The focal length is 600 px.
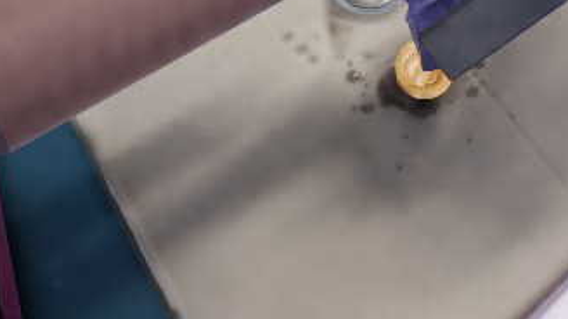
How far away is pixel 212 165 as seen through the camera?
0.339 m

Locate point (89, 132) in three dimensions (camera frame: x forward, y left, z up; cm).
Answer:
(35.8, 10.9, 1.5)

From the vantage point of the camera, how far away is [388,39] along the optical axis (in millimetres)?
356

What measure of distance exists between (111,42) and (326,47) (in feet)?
0.882

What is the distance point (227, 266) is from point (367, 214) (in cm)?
7.8

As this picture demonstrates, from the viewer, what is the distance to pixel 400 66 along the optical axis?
1.128 feet

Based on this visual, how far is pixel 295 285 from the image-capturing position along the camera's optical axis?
30.6 centimetres

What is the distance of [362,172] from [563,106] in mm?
119

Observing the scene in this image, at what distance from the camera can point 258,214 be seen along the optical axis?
0.324 metres

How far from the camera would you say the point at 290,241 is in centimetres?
31.6

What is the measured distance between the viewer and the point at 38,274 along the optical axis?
0.334 m

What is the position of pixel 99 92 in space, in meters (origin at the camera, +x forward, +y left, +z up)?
(0.106, 0.031, 0.011)

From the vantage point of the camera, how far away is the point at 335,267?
30.7cm

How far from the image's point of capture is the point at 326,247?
0.312 m

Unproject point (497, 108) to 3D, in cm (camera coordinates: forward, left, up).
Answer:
(32.9, -12.0, 2.9)
